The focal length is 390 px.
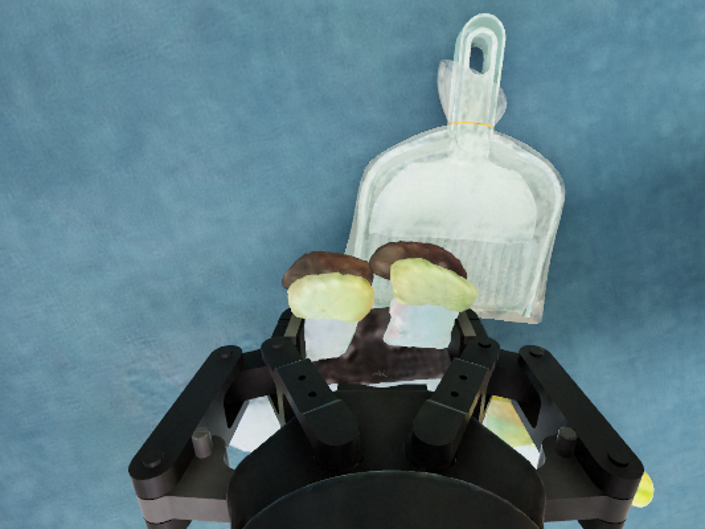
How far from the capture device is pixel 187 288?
322 mm

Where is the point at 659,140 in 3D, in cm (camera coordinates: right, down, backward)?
(22.9, -9.2, -27.8)

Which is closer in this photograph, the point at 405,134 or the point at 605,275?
the point at 405,134

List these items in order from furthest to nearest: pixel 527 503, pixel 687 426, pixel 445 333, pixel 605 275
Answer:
pixel 687 426
pixel 605 275
pixel 445 333
pixel 527 503

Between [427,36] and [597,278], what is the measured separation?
0.228 metres

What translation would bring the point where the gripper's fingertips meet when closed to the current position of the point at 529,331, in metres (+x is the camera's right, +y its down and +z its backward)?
(0.136, 0.031, -0.122)

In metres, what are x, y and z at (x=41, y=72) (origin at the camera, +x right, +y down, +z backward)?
(-0.220, -0.137, -0.285)

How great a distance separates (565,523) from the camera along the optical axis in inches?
14.50

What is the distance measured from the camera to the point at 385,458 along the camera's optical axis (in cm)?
10.5

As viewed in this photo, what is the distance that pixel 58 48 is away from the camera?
0.922ft

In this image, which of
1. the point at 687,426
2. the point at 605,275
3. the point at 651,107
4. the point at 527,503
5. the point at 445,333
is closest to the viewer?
the point at 527,503

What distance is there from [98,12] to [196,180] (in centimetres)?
12.5

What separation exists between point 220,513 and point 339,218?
0.734ft

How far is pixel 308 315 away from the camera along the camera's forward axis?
0.168 m

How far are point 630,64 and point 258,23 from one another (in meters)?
0.264

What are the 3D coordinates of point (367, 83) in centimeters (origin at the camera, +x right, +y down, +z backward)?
(1.1, -13.0, -27.8)

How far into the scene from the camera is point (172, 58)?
0.279 metres

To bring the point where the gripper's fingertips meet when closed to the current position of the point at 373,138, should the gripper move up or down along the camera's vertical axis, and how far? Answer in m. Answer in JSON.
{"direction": "up", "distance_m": 0.120}

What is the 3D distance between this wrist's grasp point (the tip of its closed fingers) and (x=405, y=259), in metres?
0.041

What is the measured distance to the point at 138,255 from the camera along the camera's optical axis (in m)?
0.317

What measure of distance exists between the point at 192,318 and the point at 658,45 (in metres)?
0.406

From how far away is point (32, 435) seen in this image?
1.192ft

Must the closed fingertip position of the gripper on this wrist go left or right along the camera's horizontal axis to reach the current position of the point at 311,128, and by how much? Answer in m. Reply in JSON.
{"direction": "left", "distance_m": 0.043}

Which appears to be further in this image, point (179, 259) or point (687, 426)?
point (687, 426)

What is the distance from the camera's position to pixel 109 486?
1.229 ft

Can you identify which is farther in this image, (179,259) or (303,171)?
(179,259)

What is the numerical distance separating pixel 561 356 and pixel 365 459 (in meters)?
0.283
